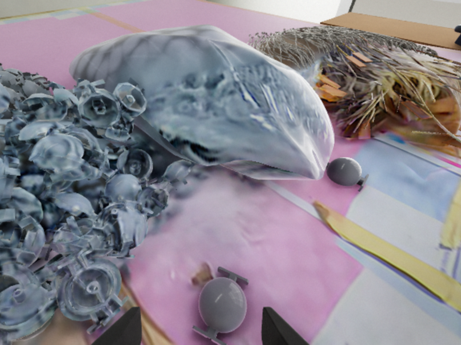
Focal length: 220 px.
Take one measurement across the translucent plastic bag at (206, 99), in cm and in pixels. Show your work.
Real size ≈ 10.3 cm
Edges: (176, 155), (240, 40)
Size in the image = √((240 - 176)² + (155 - 40)²) = 132 px
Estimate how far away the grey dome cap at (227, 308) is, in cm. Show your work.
Real size ≈ 2.3 cm
Edges: (199, 295), (244, 317)
Size in the image = √((244 - 199)² + (317 - 295)²) = 50 px
Depth = focal length × real size / size in the image = 220 × 2.3 / 50 = 10.1 cm
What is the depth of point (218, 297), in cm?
10.5
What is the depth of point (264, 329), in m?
0.082
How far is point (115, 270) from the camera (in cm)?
11.0
